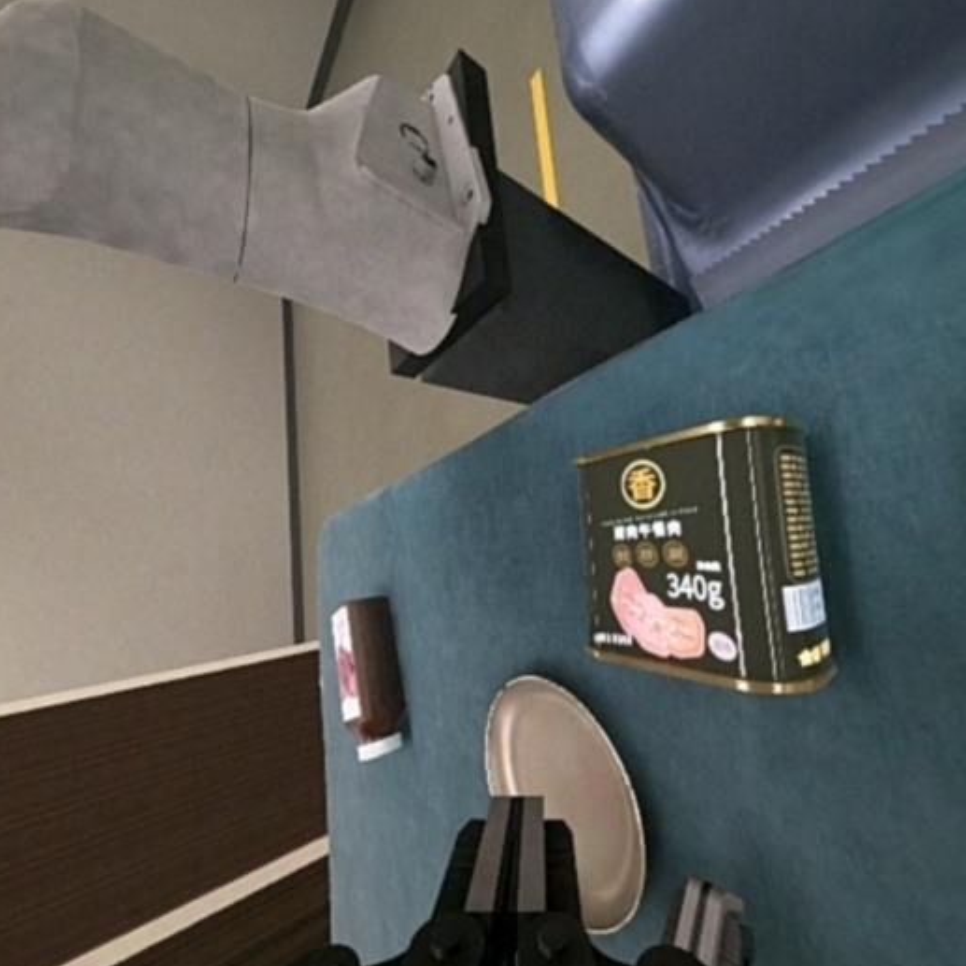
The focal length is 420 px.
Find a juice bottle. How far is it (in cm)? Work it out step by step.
Pixel: (378, 709)
Edges: (359, 598), (379, 739)
Size in the image = √((379 − 359)² + (739 − 598)²) = 142 px
Physical size ≈ 14.2 cm
Depth = focal length × physical size / size in the image = 420 × 14.2 / 142 = 42.0 cm
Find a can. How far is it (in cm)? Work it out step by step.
Pixel: (692, 589)
Edges: (684, 429), (714, 685)
Size in the image = √((714 − 684)² + (685 − 429)²) = 258 px
Physical size ≈ 9.0 cm
Depth = focal length × physical size / size in the image = 420 × 9.0 / 258 = 14.7 cm
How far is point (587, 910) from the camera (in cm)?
24.4
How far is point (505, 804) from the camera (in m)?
0.105
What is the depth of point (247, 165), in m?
0.240
